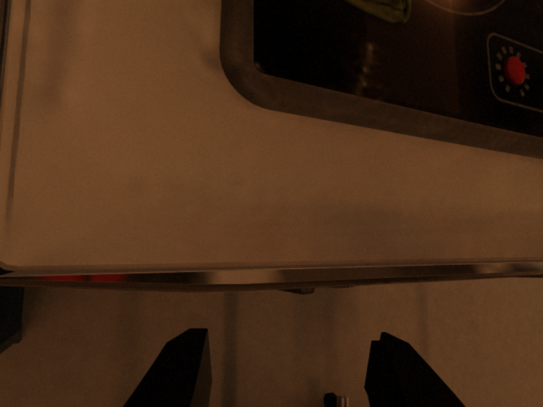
end effector lateral offset to the surface at [416, 97] ... 4.5 cm right.
three-part fingertip move to the surface at [176, 1] ... 3.1 cm left, 10.5 cm up, 1.9 cm forward.
required vertical end effector shift to the surface at [416, 97], wrist frame ... 7.7 cm up.
the surface at [392, 116] distance from fingertips ... 8.5 cm.
